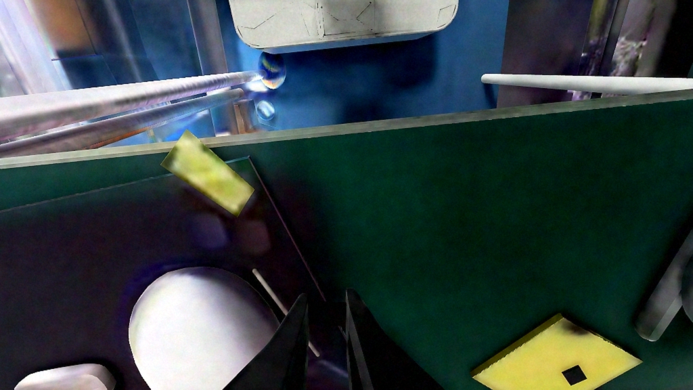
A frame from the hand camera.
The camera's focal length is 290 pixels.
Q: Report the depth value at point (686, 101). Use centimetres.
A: Around 12.0 cm
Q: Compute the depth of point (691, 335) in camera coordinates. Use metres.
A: Around 0.179 m
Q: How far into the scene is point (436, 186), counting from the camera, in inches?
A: Around 5.1 in
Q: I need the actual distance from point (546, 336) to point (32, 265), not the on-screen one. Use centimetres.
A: Around 26.9 cm
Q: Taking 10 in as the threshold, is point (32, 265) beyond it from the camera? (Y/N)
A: N
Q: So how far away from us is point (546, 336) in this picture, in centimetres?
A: Around 16.6 cm
